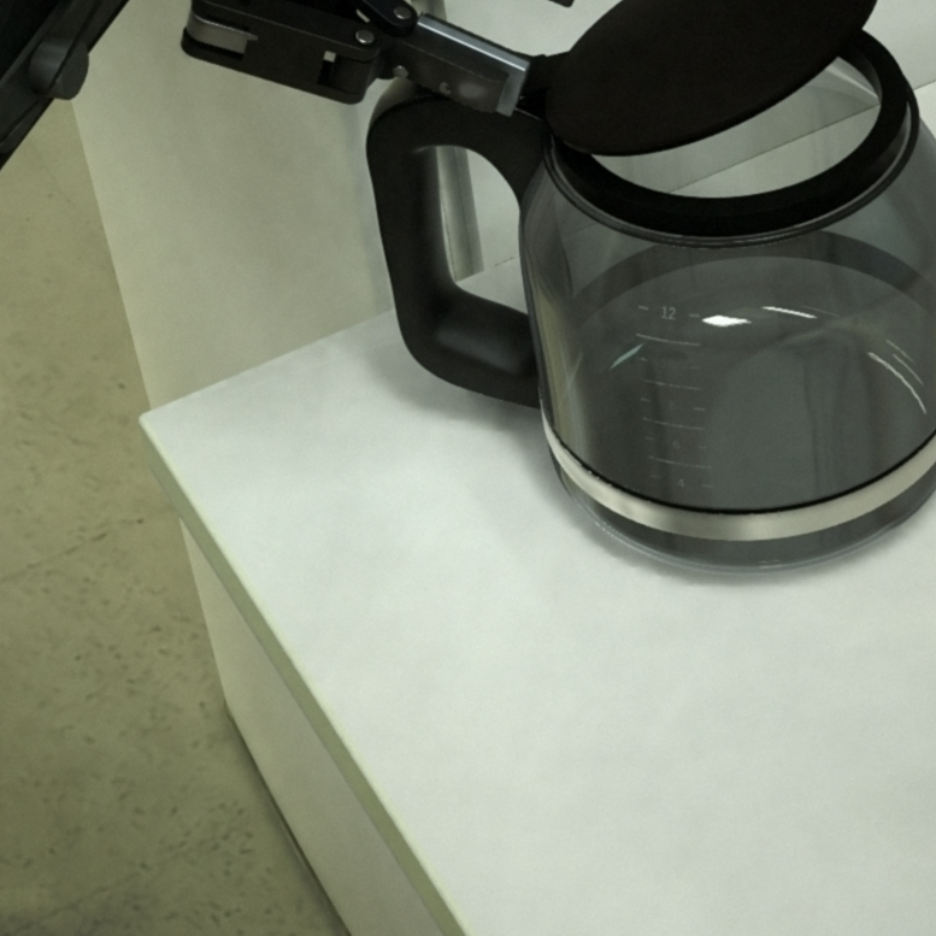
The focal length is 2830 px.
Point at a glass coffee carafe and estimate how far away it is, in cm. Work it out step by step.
Pixel: (702, 329)
Edges: (595, 21), (787, 571)
Size in pixels = sqrt((787 - 595)**2 + (571 - 21)**2) = 583 px
Physical size ~ 19.5 cm
Distance = focal length * physical size / size in pixels = 2830 * 19.5 / 583 = 94.7 cm
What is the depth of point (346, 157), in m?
1.093
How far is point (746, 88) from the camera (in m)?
0.865
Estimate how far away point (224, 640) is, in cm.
176.4
